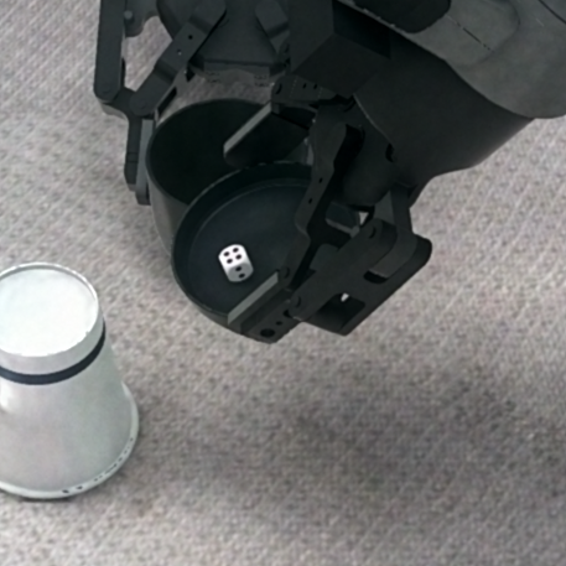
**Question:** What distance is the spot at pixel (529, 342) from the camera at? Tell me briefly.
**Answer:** From the lens, the spot at pixel (529, 342) is about 1051 mm away.

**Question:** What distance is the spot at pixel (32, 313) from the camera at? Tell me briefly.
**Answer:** From the lens, the spot at pixel (32, 313) is about 956 mm away.

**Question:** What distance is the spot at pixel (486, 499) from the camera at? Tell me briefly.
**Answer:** From the lens, the spot at pixel (486, 499) is about 994 mm away.

